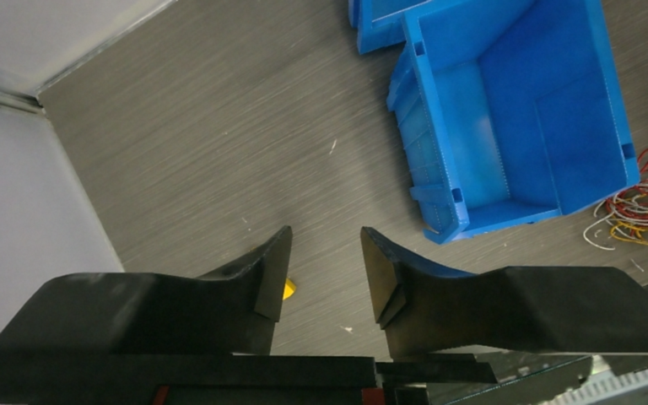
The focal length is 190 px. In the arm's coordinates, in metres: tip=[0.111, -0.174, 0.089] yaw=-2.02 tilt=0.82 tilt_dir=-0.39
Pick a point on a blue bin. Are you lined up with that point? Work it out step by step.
Blue bin: at (537, 125)
Going straight down, the gripper lands at: (334, 208)
Offset right in the picture ≈ 0.233 m
Offset up in the picture ≈ 0.097 m
Picture right, in the arm's axes = (cos(yaw), sin(yaw)) = (cos(-2.02), sin(-2.02)) = (-0.434, -0.901)
Picture up, in the arm's axes = (-sin(yaw), cos(yaw)) = (0.901, -0.434)
Move = offset right * picture right + offset up * picture up = 0.233 * (-0.434, -0.901) + 0.097 * (0.901, -0.434) = (-0.014, -0.252) m
New position = tip + move = (0.111, -0.174) + (-0.014, -0.252) = (0.097, -0.426) m
Length of the move = sqrt((-0.014)^2 + (-0.252)^2) = 0.252 m
Lined up (within 0.02 m)? 0.252 >= 0.02, so no
